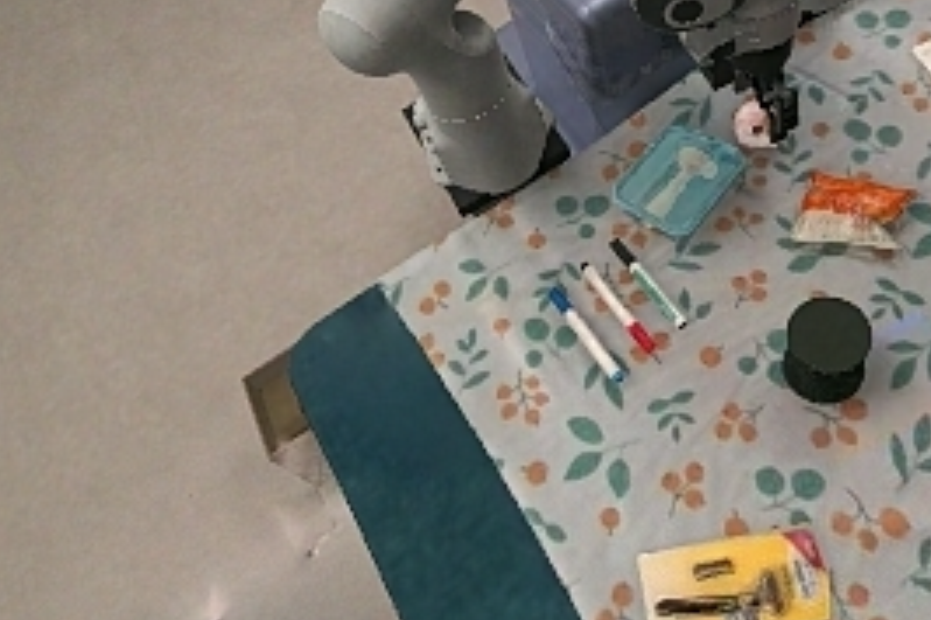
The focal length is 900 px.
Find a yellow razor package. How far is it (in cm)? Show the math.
Position in the image: (677, 579)
Edges: (641, 600), (825, 572)
Span in the image = √((825 − 641)² + (600 − 572)²) = 186 px
Real span ≈ 18.8 cm
Distance from the camera = focal length × real span ÷ span in the image = 900 × 18.8 ÷ 186 = 91.0 cm
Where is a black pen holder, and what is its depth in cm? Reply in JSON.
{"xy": [834, 362], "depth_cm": 90.8}
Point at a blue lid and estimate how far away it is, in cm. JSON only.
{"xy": [691, 155], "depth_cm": 112.2}
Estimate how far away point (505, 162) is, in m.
1.16
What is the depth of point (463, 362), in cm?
110.7
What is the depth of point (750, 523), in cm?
94.7
